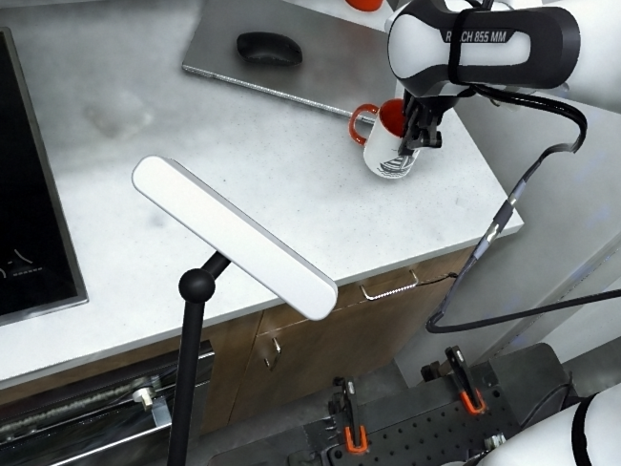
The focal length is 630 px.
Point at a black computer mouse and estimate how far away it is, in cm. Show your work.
Position in the image: (279, 56)
Opposite edges: (237, 46), (301, 51)
Apparent size = √((301 - 237)² + (51 - 46)²) = 64 px
True size ≈ 10.9 cm
Depth = focal length · true size / apparent size = 630 · 10.9 / 64 = 107.3 cm
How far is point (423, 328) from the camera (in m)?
1.642
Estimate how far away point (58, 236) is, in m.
0.843
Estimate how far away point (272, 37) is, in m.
1.072
